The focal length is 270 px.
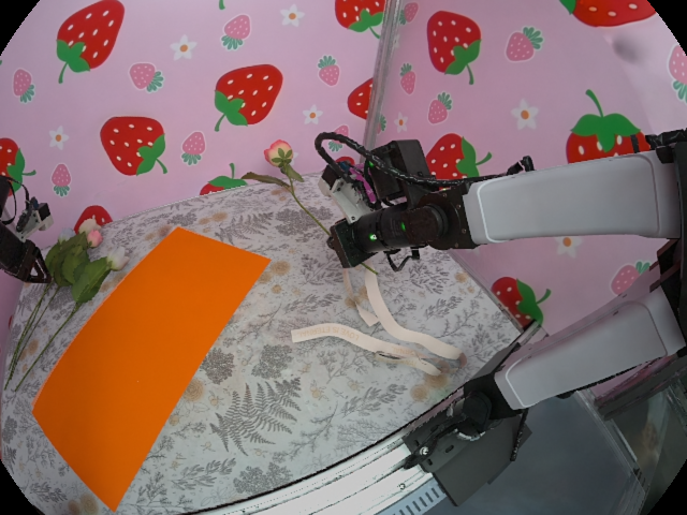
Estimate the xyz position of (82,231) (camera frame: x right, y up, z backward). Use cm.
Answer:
(-67.1, 6.8, -47.5)

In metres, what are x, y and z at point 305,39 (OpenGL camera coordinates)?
(-0.099, 0.570, -0.553)

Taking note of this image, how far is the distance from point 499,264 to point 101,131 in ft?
3.367

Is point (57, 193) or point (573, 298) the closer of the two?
point (573, 298)

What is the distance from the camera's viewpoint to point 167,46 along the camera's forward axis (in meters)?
0.405

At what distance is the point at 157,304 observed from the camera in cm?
43.3

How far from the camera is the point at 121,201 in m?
0.587

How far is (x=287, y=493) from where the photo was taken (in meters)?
0.258

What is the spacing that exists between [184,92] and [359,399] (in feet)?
2.473

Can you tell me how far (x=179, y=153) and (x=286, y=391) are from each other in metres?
0.638

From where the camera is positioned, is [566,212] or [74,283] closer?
[566,212]

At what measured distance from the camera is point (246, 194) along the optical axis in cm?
71.1

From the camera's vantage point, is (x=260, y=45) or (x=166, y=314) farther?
(x=260, y=45)

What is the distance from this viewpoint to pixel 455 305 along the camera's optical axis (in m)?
0.522

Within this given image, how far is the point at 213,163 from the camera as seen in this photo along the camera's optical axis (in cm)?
68.0

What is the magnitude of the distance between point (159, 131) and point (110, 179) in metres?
0.195

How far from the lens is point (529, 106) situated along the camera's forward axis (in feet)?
1.261
